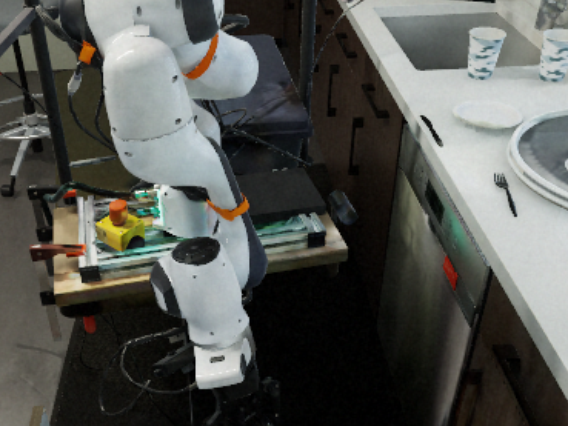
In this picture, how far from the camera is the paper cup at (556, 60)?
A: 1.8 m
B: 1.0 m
A
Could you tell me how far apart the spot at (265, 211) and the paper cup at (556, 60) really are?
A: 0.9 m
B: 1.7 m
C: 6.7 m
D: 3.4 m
A
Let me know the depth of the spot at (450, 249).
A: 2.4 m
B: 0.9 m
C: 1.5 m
C
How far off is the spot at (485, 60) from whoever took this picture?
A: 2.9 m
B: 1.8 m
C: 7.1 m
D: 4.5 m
B
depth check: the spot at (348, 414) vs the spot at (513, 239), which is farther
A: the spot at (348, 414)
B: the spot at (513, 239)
A
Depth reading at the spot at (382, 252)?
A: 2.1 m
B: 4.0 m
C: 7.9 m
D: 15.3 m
A
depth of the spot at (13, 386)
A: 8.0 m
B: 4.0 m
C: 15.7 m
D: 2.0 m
D
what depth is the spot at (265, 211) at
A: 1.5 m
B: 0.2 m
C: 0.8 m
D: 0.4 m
A
